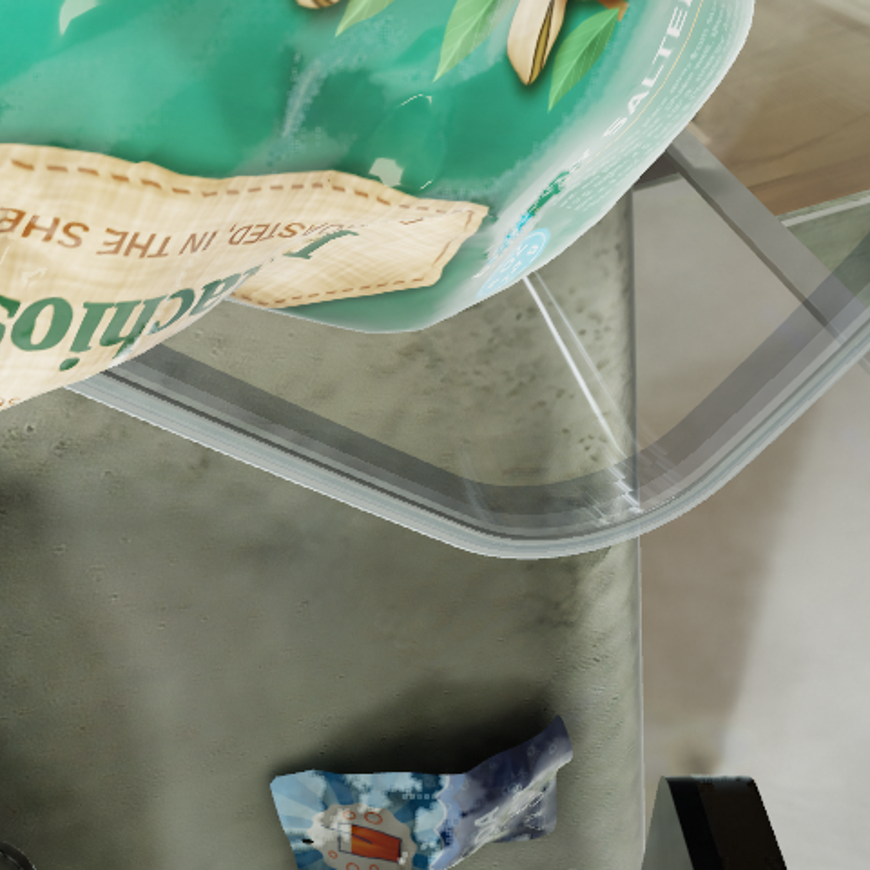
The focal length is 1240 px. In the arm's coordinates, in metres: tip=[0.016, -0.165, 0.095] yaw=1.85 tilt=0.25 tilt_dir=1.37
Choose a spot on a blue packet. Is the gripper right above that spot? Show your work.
Blue packet: pixel (385, 816)
Going straight down, the gripper lands at: (164, 300)
Error right in the image ~ 0.059 m
Error up in the image ~ -0.272 m
Image right, in the arm's axes = (cos(yaw), sin(yaw)) = (cos(1.85), sin(1.85)) = (-0.276, 0.961)
Image up, in the arm's axes = (-sin(yaw), cos(yaw)) = (-0.961, -0.276)
Move = error right * image right + error up * image up = 0.059 * (-0.276, 0.961) + (-0.272) * (-0.961, -0.276) = (0.245, 0.132) m
New position = tip + move = (0.016, -0.165) + (0.245, 0.132) = (0.261, -0.033) m
Distance to move = sqrt(0.245**2 + 0.132**2) = 0.278 m
Lined up (within 0.02 m)? 0.278 >= 0.02, so no
